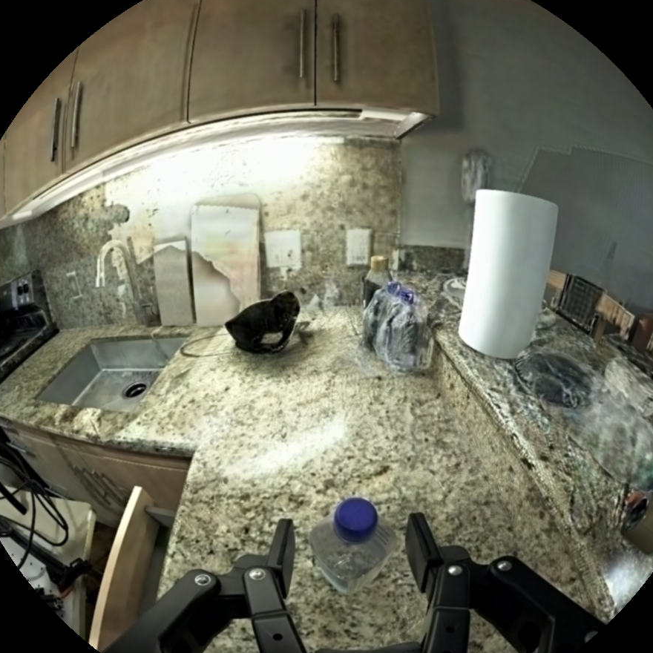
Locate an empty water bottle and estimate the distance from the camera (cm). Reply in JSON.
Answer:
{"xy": [341, 573], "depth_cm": 13.9}

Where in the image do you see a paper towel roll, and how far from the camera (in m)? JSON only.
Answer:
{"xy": [505, 235], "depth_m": 0.340}

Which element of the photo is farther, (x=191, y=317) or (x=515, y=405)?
(x=191, y=317)

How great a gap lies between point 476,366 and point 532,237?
9.15 inches

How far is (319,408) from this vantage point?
496 mm

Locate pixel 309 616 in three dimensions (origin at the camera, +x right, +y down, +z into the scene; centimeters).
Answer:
(-2.3, 31.3, 17.0)

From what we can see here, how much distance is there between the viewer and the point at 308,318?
2.857ft

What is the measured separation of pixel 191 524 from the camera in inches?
10.59

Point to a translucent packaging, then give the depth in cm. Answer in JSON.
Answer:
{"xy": [602, 406], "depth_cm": 21.9}

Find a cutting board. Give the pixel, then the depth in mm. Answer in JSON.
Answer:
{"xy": [238, 269], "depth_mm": 803}

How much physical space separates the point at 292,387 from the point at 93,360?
0.914 m

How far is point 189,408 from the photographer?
491 millimetres

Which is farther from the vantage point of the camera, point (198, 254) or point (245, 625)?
point (198, 254)

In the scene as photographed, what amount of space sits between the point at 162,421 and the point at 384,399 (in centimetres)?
45.3

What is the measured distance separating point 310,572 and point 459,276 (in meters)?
0.993

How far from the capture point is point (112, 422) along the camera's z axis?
43.1cm

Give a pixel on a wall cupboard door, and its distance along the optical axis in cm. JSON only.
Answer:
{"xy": [372, 40], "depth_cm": 33.8}

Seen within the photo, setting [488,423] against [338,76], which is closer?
[488,423]

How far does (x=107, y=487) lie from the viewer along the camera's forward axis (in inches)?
18.91

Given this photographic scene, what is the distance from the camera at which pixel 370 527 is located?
0.450 feet

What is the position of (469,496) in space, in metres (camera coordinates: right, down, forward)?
(0.206, 0.245, 0.297)

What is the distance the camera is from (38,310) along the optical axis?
773mm
